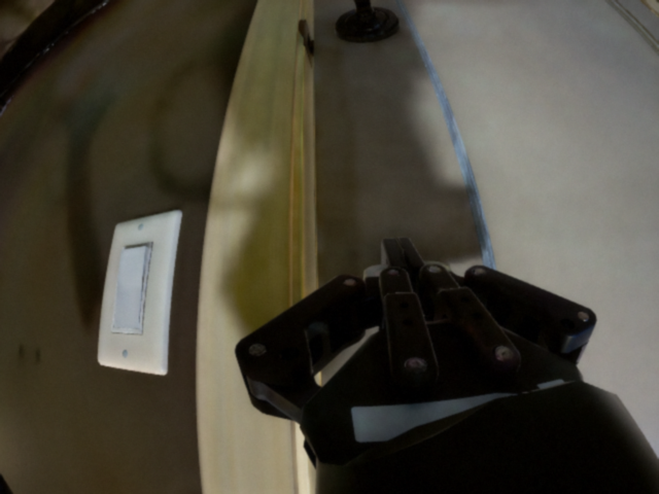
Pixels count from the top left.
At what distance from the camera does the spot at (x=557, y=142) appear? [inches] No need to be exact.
8
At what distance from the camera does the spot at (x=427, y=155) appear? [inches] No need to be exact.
8
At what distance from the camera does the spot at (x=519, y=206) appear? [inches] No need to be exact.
7
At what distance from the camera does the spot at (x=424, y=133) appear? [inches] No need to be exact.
8
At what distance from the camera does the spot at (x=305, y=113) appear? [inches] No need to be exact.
9
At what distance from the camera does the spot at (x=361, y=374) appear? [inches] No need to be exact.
3
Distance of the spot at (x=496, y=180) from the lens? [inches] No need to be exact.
8
